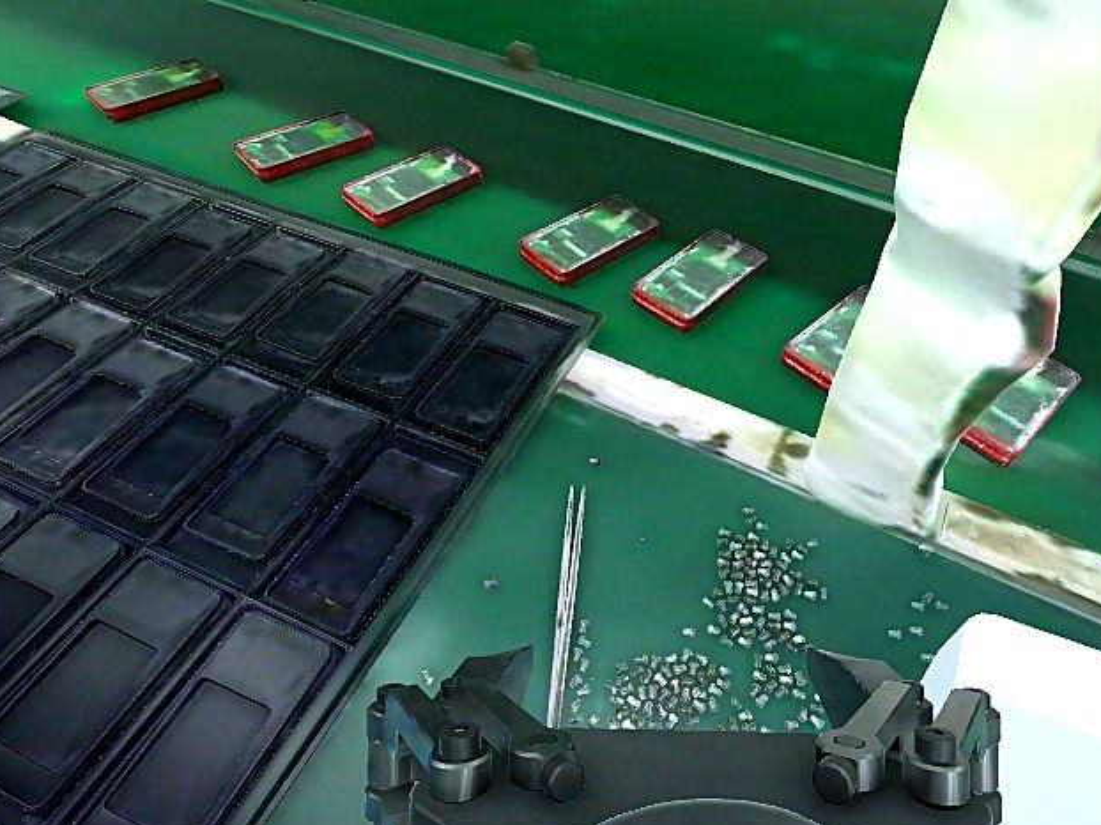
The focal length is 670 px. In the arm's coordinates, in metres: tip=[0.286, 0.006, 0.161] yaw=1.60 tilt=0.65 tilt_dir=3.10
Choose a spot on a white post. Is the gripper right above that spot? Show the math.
White post: pixel (990, 243)
Spot straight below the gripper: (644, 751)
Gap right in the image ≈ 0.124 m
Gap up in the image ≈ 0.142 m
Image right, in the arm's axes = (cos(yaw), sin(yaw)) = (cos(1.60), sin(1.60)) = (-0.029, 1.000)
Image up, in the arm's axes = (-sin(yaw), cos(yaw)) = (-1.000, -0.029)
Move = gap right * image right + gap up * image up = 0.124 * (-0.029, 1.000) + 0.142 * (-1.000, -0.029) = (-0.146, 0.120) m
Goal = tip + move = (0.286, 0.006) + (-0.146, 0.120) = (0.140, 0.126) m
Distance to move = sqrt((-0.146)^2 + 0.120^2) = 0.189 m
Lined up (within 0.02 m)? 0.189 >= 0.02, so no
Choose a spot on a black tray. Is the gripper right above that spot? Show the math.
Black tray: pixel (273, 781)
Spot straight below the gripper: (644, 751)
Gap right in the image ≈ -0.170 m
Gap up in the image ≈ -0.017 m
Image right, in the arm's axes = (cos(yaw), sin(yaw)) = (cos(1.60), sin(1.60)) = (-0.029, 1.000)
Image up, in the arm's axes = (-sin(yaw), cos(yaw)) = (-1.000, -0.029)
Move = gap right * image right + gap up * image up = -0.170 * (-0.029, 1.000) + (-0.017) * (-1.000, -0.029) = (0.022, -0.170) m
Goal = tip + move = (0.286, 0.006) + (0.022, -0.170) = (0.308, -0.164) m
Distance to move = sqrt(0.022^2 + (-0.170)^2) = 0.171 m
Lined up (within 0.02 m)? 0.171 >= 0.02, so no
